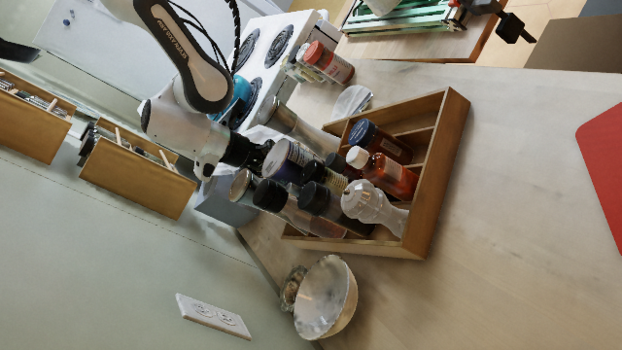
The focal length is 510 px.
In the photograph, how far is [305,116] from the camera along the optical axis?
1.32 m

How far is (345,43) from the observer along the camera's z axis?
57.39 inches

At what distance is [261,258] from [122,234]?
0.37 m

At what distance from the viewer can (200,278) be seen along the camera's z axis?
2.869 ft

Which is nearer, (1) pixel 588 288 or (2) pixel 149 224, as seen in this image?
(1) pixel 588 288

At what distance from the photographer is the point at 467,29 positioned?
994mm

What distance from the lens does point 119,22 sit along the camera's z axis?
2205mm

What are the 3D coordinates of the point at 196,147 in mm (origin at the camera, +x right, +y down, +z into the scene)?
(-240, -58, 1062)

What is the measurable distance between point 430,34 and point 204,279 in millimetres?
695

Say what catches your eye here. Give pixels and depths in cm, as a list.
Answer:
- small white cloth (340,111): 116.2 cm
- bowl (336,301): 84.5 cm
- condiment container (371,204): 69.0 cm

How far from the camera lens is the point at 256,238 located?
4.046 ft

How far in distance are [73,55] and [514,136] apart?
2.02 m

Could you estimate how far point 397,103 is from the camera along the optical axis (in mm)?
880

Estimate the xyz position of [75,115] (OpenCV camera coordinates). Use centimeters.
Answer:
(-83.2, -21.1, 178.9)

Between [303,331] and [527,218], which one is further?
[303,331]

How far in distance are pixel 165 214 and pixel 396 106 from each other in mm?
579

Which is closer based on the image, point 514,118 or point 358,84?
point 514,118

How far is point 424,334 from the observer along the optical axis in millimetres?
668
